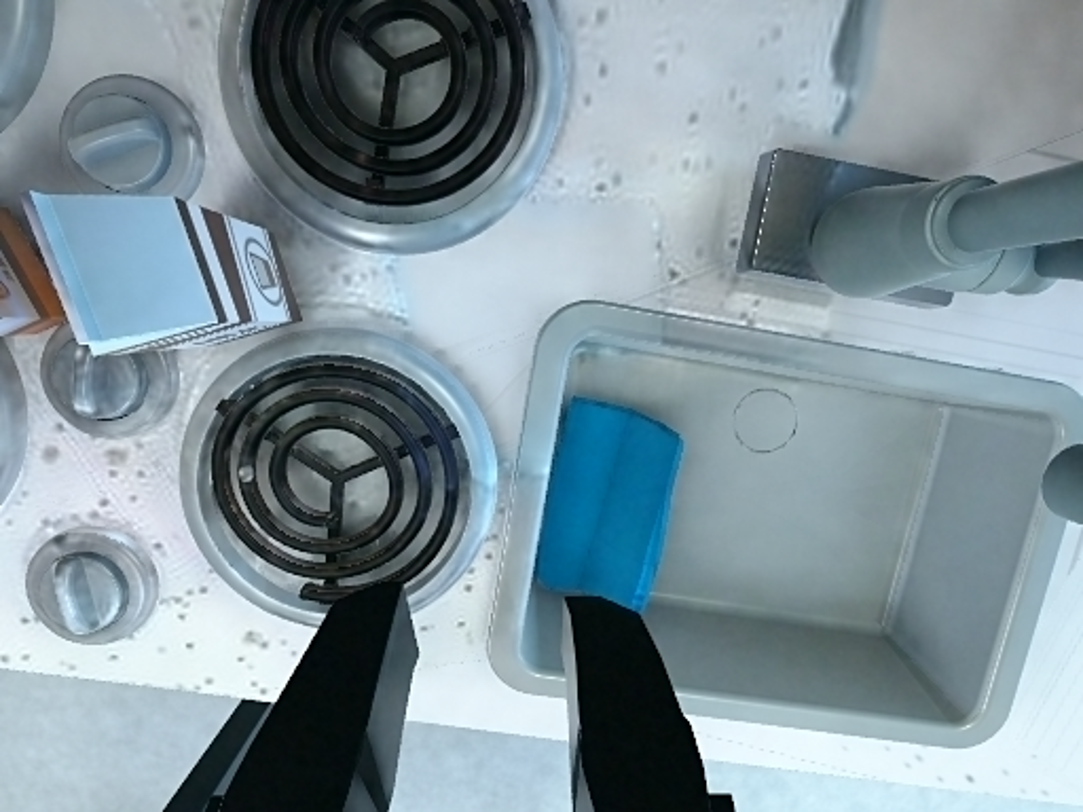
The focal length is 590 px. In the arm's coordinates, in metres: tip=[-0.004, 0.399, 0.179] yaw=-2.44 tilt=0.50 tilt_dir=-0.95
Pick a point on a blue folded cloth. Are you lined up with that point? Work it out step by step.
Blue folded cloth: at (599, 491)
Going straight down, the gripper lands at: (502, 455)
Offset right in the image ≈ 0.053 m
Offset up in the image ≈ -0.034 m
Image right, in the arm's axes = (cos(yaw), sin(yaw)) = (cos(-2.44), sin(-2.44)) = (-0.764, -0.645)
Image up, in the arm's axes = (-sin(yaw), cos(yaw)) = (0.645, -0.764)
Move = offset right × image right + offset up × image up = 0.053 × (-0.764, -0.645) + (-0.034) × (0.645, -0.764) = (-0.062, -0.008) m
Goal = tip + move = (-0.004, 0.399) + (-0.062, -0.008) = (-0.066, 0.391) m
Length of the move = √((-0.062)² + (-0.008)²) = 0.063 m
Lined up (within 0.02 m)? 0.063 ≥ 0.02, so no
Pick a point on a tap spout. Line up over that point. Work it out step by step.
Tap spout: at (1012, 216)
Going straight down, the gripper lands at: (502, 455)
Offset right in the image ≈ 0.139 m
Offset up in the image ≈ 0.088 m
Image right, in the arm's axes = (cos(yaw), sin(yaw)) = (cos(-2.44), sin(-2.44)) = (-0.764, -0.645)
Image up, in the arm's axes = (-sin(yaw), cos(yaw)) = (0.645, -0.764)
Move = offset right × image right + offset up × image up = 0.139 × (-0.764, -0.645) + 0.088 × (0.645, -0.764) = (-0.049, -0.157) m
Goal = tip + move = (-0.004, 0.399) + (-0.049, -0.157) = (-0.053, 0.242) m
Length of the move = √((-0.049)² + (-0.157)²) = 0.164 m
Lined up before the move (within 0.02 m)? 0.164 ≥ 0.02, so no
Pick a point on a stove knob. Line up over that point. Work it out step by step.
Stove knob: at (111, 140)
Going straight down, the gripper lands at: (502, 455)
Offset right in the image ≈ -0.144 m
Offset up in the image ≈ 0.126 m
Image right, in the arm's axes = (cos(yaw), sin(yaw)) = (cos(-2.44), sin(-2.44)) = (-0.764, -0.645)
Image up, in the arm's axes = (-sin(yaw), cos(yaw)) = (0.645, -0.764)
Move = offset right × image right + offset up × image up = -0.144 × (-0.764, -0.645) + 0.126 × (0.645, -0.764) = (0.191, -0.003) m
Goal = tip + move = (-0.004, 0.399) + (0.191, -0.003) = (0.187, 0.396) m
Length of the move = √(0.191² + (-0.003)²) = 0.191 m
Lined up before the move (within 0.02 m)? 0.191 ≥ 0.02, so no
